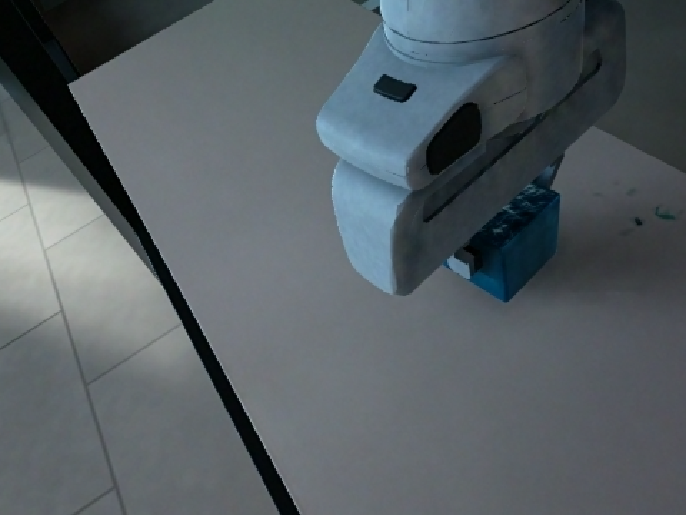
Camera distance of the spot at pixel column 552, row 42? The camera is 25.2 cm from the spot at pixel column 552, row 42.
Depth of the spot at pixel column 483, row 262 from the viewer? About 37.4 cm.
What is the distance between the camera and the spot at pixel column 50, row 86? Estimated at 112.6 cm.
ok so the spot at pixel column 685, row 13 and the spot at pixel column 143, row 228, which one is further away from the camera in this shot Farther: the spot at pixel column 685, row 13
What's the depth to the spot at pixel column 503, row 89? Close to 25.5 cm.
